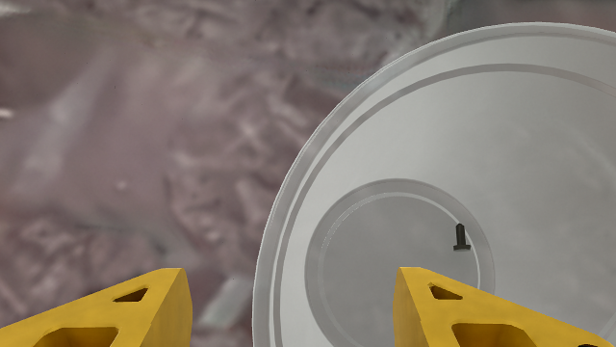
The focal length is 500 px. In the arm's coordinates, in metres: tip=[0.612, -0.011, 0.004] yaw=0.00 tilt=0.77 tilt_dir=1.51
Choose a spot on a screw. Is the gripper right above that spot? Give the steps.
Screw: at (461, 228)
Where the gripper would land: (288, 272)
Offset right in the image ≈ 0.076 m
Offset up in the image ≈ 0.013 m
Image right, in the arm's axes = (cos(yaw), sin(yaw)) = (cos(0.00), sin(0.00)) = (1.000, 0.000)
Image up, in the arm's axes = (-sin(yaw), cos(yaw)) = (0.000, 1.000)
Move = offset right × image right + offset up × image up = 0.076 × (1.000, 0.000) + 0.013 × (0.000, 1.000) = (0.076, 0.013) m
Target = tip + move = (0.612, -0.011) + (0.076, 0.013) = (0.688, 0.002) m
Distance to move = √(0.076² + 0.013²) = 0.077 m
Lined up (within 0.02 m)? 0.077 ≥ 0.02, so no
